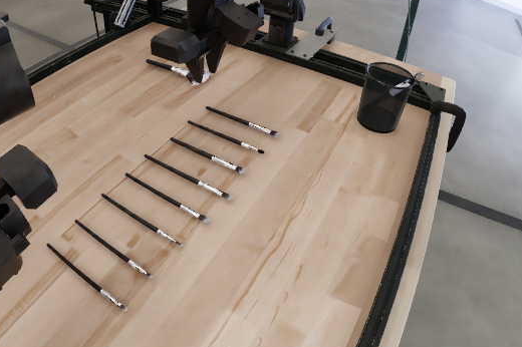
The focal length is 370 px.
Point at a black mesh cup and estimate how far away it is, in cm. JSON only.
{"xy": [377, 91], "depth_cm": 58.4}
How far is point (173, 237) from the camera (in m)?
0.412
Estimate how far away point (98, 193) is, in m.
0.444
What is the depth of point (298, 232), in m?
0.444
